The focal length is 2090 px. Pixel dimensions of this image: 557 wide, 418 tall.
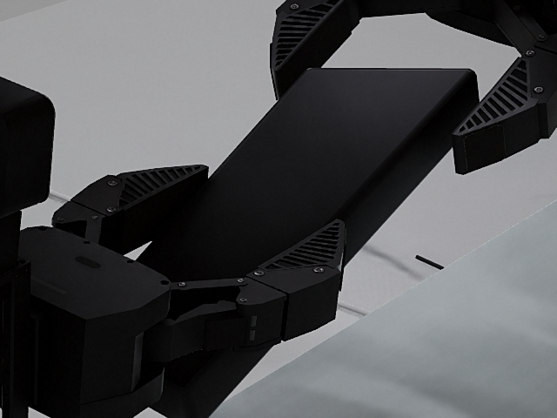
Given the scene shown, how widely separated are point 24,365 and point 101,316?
0.132ft

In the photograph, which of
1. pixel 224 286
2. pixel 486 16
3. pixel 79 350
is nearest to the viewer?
pixel 79 350

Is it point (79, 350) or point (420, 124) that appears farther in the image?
point (420, 124)

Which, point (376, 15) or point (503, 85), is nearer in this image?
point (503, 85)

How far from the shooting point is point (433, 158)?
103.7 cm

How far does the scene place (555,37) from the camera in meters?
1.06

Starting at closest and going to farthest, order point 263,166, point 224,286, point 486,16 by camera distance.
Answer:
1. point 224,286
2. point 263,166
3. point 486,16

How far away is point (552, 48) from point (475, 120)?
6.3 centimetres

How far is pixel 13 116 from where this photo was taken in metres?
0.80

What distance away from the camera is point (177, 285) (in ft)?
2.98

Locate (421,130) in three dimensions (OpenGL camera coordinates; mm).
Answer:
(70, 39, -1020)

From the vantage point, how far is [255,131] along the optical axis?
1034 millimetres

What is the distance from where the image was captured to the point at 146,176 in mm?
1004

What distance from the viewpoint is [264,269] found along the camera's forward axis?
93.0cm

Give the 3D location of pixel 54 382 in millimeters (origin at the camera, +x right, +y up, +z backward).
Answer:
(-93, -72, -869)

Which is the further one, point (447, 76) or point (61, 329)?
point (447, 76)

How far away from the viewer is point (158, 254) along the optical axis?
0.98 metres

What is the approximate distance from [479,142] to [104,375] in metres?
0.26

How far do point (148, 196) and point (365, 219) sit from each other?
105mm

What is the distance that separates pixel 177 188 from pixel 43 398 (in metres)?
0.16

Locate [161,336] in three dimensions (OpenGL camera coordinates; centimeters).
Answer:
(-5.0, -5.4, -88.5)

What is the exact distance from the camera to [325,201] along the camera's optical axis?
99.2 cm

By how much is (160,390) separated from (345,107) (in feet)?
0.68
